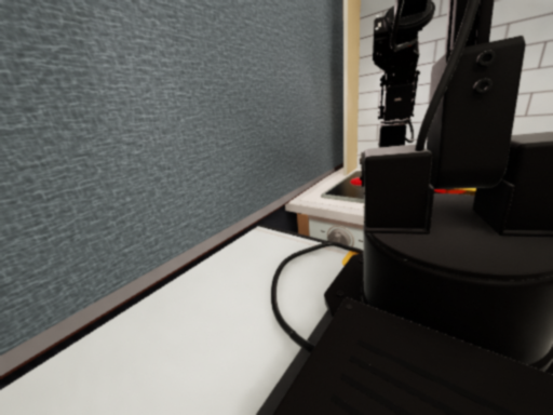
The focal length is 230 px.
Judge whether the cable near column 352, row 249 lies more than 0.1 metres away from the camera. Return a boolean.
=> true
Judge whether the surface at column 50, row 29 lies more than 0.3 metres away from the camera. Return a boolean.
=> false
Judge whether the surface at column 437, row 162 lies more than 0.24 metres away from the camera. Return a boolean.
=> false
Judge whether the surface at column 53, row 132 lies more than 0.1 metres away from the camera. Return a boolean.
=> true
